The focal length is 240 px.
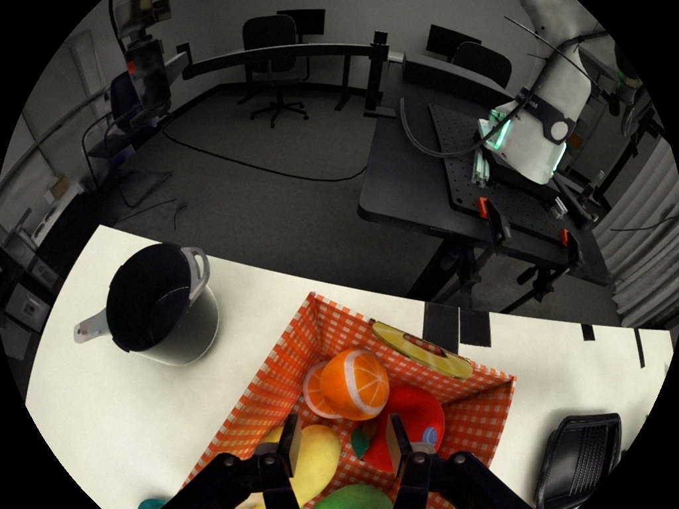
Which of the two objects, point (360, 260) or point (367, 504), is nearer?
point (367, 504)

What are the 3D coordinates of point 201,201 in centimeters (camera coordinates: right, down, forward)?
(-95.0, -36.7, 143.6)

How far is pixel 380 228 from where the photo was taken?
4.559ft

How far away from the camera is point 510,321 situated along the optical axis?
27.0cm

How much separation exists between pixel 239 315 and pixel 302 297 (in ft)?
0.26

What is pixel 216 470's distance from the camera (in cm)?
6.3

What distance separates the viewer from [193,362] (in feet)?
0.71

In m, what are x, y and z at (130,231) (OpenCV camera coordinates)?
(-1.481, -0.162, 1.248)

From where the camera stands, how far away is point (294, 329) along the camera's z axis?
0.517 ft

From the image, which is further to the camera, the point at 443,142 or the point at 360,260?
the point at 360,260

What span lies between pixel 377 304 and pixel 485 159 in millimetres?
345

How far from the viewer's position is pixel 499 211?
11.09 inches

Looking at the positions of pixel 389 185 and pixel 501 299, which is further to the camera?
pixel 501 299

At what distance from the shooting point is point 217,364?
0.22 m

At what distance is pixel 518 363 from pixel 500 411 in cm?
16.3

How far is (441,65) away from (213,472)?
4.059 ft

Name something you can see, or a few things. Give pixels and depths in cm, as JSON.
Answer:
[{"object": "dark blue chair", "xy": [120, 118], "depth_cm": 92.8}]

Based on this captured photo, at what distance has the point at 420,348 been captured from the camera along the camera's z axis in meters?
0.14
